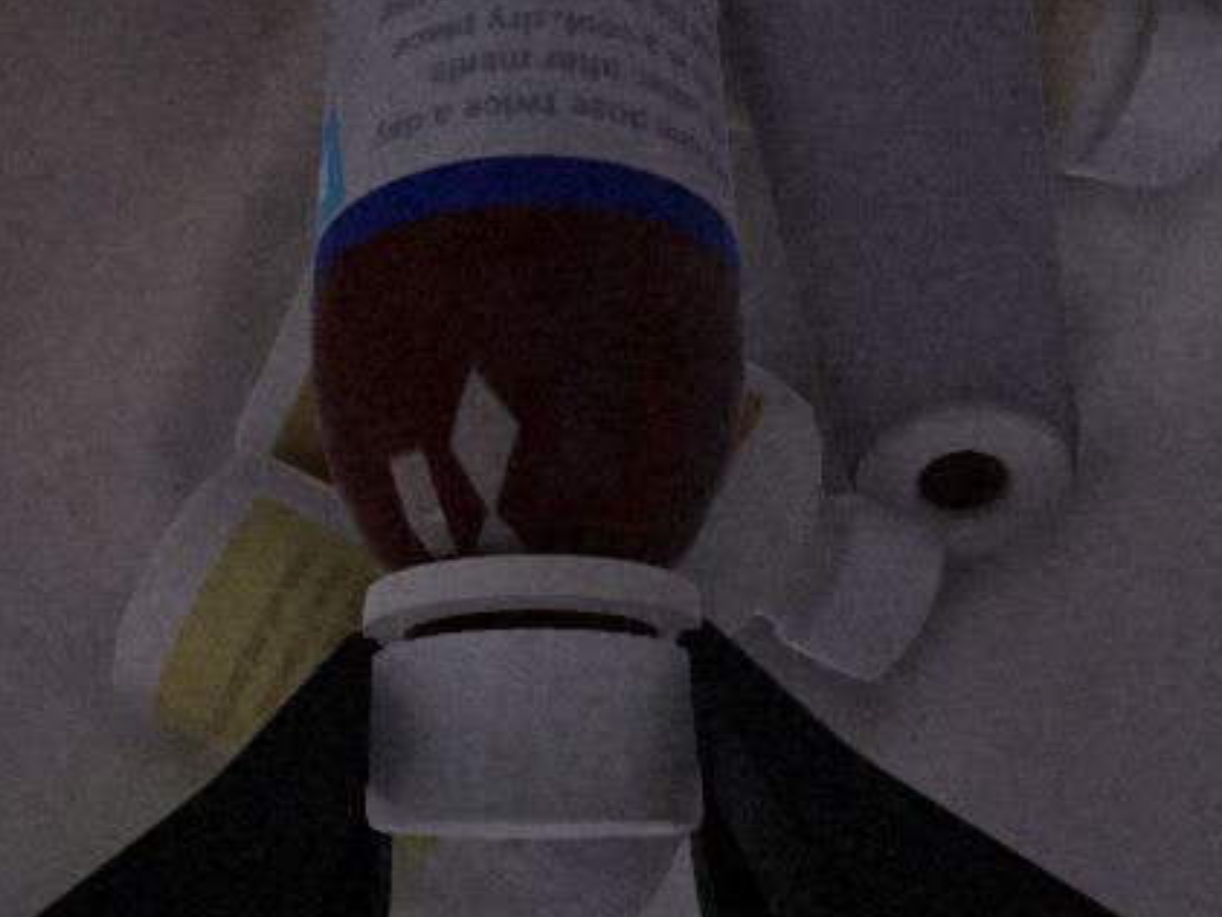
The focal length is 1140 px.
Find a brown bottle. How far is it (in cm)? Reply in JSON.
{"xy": [489, 15], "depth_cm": 10.9}
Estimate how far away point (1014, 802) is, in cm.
15.3
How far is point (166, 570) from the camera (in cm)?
14.1
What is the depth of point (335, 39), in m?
0.125
